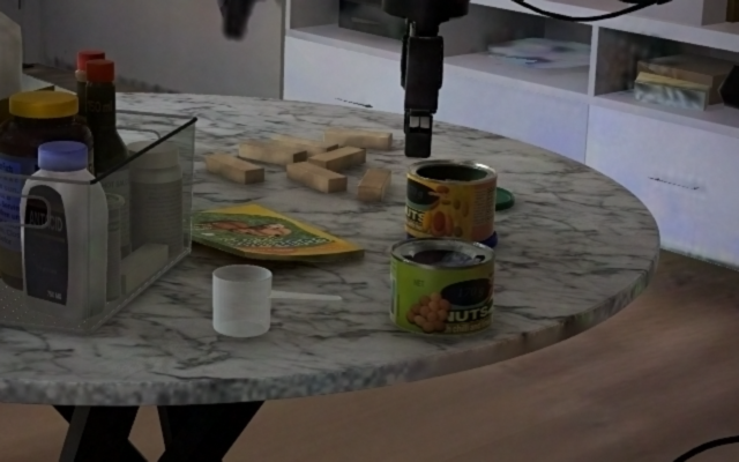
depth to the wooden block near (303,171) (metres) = 1.88
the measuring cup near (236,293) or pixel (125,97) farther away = pixel (125,97)
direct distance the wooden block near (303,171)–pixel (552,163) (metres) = 0.31
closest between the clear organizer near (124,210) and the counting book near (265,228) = clear organizer
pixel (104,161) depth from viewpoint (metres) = 1.52
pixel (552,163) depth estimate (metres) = 2.02
